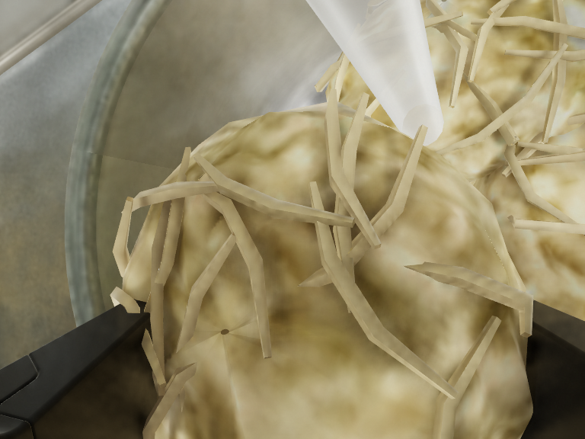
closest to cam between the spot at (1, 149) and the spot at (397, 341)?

The spot at (397, 341), I think.

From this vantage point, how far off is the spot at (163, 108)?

Approximately 6.0in.

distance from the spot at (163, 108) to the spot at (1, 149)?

The distance is about 7.4in.

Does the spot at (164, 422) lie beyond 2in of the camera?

Yes

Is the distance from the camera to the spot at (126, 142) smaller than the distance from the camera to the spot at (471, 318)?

No

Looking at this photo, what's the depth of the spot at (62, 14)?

Close to 11.3in.

